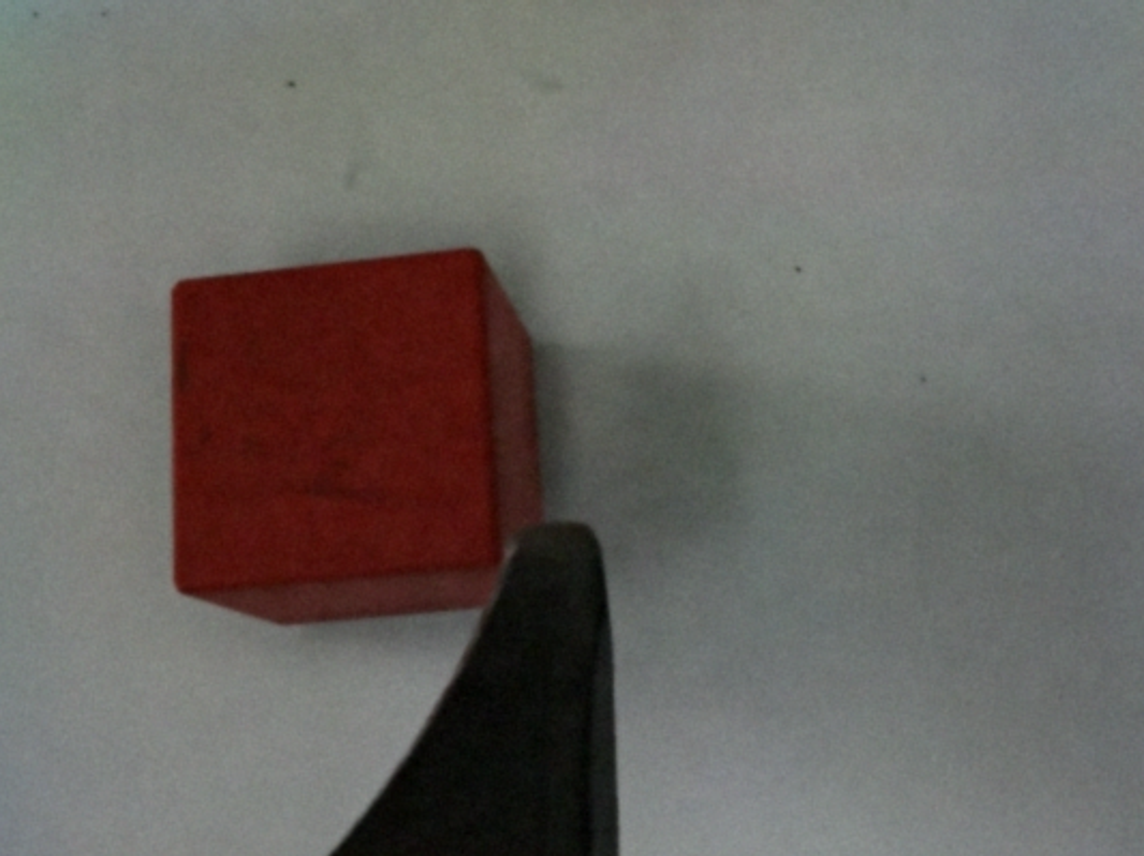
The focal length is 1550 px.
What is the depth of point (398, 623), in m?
0.275
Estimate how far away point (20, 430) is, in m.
0.292
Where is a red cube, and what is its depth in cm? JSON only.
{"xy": [359, 466], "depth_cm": 23.0}
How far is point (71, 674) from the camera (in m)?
0.279
